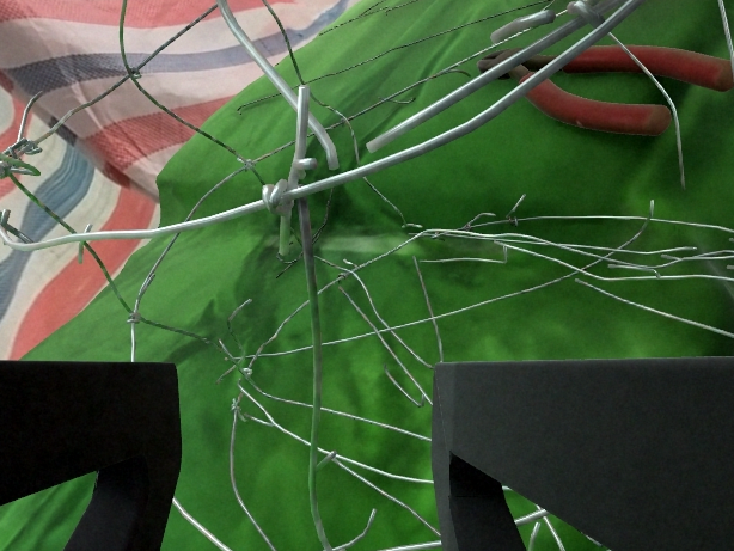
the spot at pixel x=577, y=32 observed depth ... 420 mm.
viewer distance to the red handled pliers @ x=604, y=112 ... 315 mm.
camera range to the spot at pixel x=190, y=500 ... 277 mm.
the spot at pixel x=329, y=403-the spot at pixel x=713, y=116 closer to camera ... The spot at pixel x=329, y=403.
